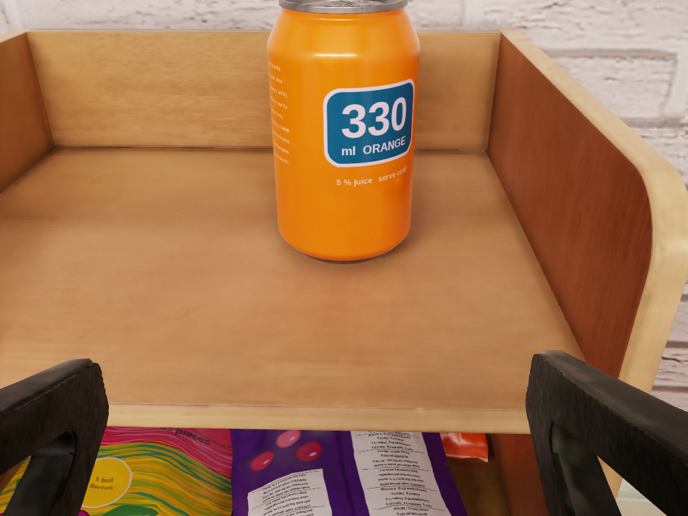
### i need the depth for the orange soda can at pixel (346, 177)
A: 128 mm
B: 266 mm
B

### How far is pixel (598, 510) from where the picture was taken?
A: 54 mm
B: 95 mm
B

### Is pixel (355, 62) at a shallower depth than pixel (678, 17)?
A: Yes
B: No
A

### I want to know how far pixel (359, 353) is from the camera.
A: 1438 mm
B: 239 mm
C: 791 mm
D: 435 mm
B

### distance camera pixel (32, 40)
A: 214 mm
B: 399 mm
B

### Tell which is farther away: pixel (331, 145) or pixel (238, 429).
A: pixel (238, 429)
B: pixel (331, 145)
A

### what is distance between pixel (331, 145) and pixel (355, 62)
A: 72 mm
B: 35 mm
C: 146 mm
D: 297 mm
B

